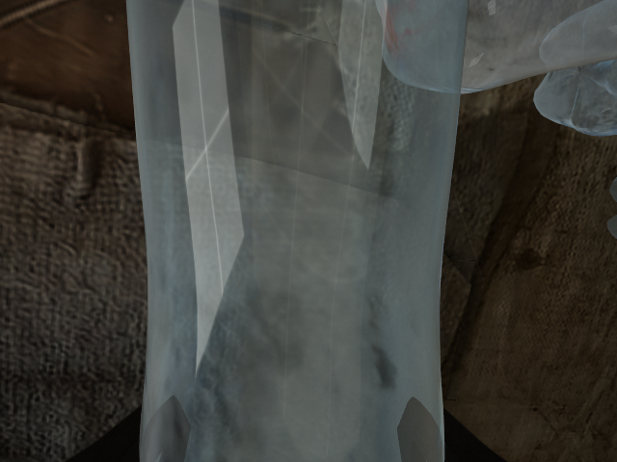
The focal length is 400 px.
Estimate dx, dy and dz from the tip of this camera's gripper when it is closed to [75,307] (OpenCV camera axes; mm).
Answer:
(-109, -7, 85)

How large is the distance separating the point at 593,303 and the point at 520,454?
4.78 inches

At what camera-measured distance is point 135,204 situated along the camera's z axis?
0.186 metres

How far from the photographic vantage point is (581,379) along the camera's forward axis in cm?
28.1

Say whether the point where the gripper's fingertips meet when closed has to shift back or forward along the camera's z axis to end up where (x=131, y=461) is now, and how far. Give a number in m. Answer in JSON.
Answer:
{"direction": "back", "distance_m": 0.036}

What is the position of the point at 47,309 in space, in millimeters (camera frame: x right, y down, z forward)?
(-124, 37, 189)

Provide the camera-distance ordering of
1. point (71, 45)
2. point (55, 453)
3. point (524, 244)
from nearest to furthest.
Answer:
point (71, 45), point (55, 453), point (524, 244)

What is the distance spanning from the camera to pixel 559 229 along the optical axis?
0.244 m

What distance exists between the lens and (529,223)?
0.239 meters

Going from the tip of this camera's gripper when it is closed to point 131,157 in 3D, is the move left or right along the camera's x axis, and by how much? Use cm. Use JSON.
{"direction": "left", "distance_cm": 7.7}

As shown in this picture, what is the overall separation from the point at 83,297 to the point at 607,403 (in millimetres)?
359

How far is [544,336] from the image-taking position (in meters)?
0.263

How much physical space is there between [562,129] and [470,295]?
109mm

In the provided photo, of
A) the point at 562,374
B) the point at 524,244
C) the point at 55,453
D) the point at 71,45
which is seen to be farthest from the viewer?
the point at 562,374

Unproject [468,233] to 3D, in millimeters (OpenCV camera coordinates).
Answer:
(93, 1, 231)

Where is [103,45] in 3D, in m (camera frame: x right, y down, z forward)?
(-0.088, -0.080, 0.171)

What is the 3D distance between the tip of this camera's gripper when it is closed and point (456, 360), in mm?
182

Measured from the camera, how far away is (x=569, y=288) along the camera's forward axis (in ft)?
0.845

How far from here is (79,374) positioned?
0.657ft

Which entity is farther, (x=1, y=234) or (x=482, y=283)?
(x=482, y=283)

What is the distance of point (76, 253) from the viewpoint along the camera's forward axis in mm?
185

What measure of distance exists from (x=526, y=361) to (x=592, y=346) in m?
0.052

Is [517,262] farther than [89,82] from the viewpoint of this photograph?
Yes

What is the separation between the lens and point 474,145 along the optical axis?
218 mm

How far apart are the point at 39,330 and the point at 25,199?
64 millimetres

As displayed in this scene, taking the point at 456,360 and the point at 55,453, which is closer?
the point at 55,453

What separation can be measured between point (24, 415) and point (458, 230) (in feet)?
0.821
